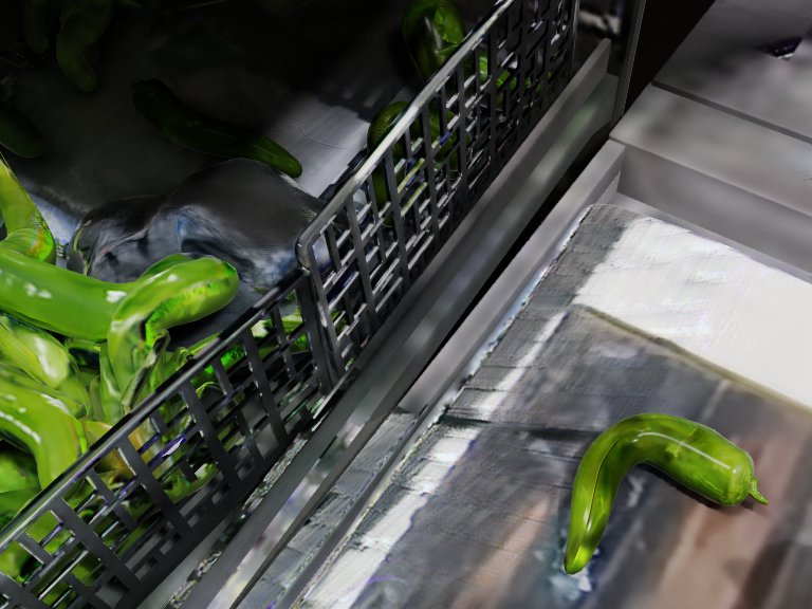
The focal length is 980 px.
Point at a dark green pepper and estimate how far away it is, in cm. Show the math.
Pixel: (11, 125)
Edges: (3, 144), (29, 118)
Size in the image = sqrt((29 - 3)**2 + (144 - 118)**2) = 37 px
Real size ~ 3.2 cm
Depth = focal length * real size / size in the image = 980 * 3.2 / 37 = 84.8 cm
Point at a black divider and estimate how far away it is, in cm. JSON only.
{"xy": [395, 275], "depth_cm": 75.4}
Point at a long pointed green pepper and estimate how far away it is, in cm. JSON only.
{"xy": [189, 121], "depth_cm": 81.8}
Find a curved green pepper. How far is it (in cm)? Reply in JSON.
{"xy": [664, 445], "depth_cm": 64.5}
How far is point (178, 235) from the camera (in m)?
0.678
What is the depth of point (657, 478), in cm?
66.7
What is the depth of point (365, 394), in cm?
70.1
